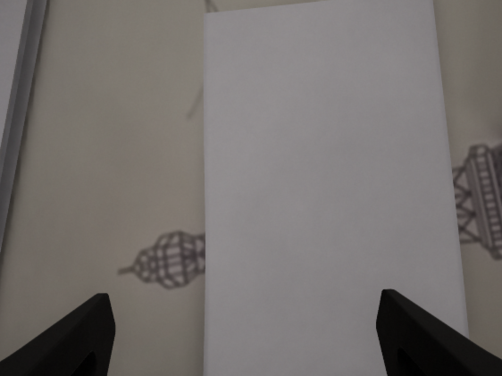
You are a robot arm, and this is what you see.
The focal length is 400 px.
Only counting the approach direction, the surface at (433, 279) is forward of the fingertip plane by two inches.
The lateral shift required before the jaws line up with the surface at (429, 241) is three inches to the right.
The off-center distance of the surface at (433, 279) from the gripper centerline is three inches to the right.
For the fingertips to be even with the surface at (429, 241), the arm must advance two inches.
